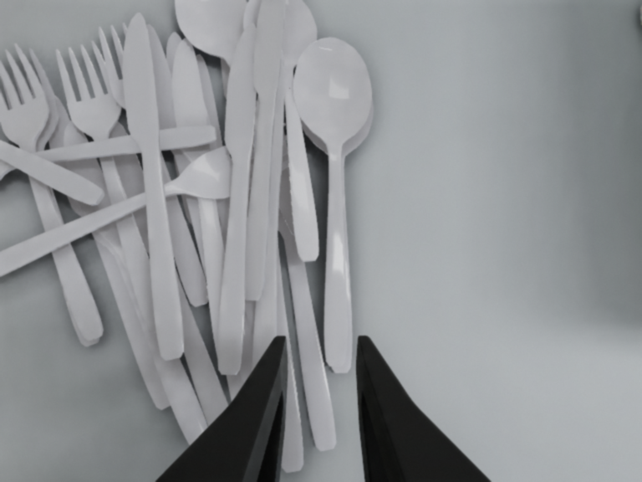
Prompt: is the camera less than 0.4 metres away from the white plastic knife at (267, 82)
Reply YES or NO.
Response: YES.

Prompt: Do you think point (44, 129) or point (150, 244) is closer to the camera?
Response: Point (150, 244) is in front.

Prompt: Work out how far point (370, 453) is from the camera's viewpoint. (Unit: m)
Response: That's 0.095 metres.

Prompt: From the white plastic knife at (267, 82), how far is the white plastic spoon at (324, 83)? (Unit: m)
Response: That's roughly 0.027 metres.

Prompt: What's the camera's distance to the white plastic spoon at (324, 83)? (Unit: m)
Response: Around 0.180 metres.

Prompt: Which has the larger depth value, point (277, 213) or point (293, 34)?
Response: Point (293, 34) lies farther out.

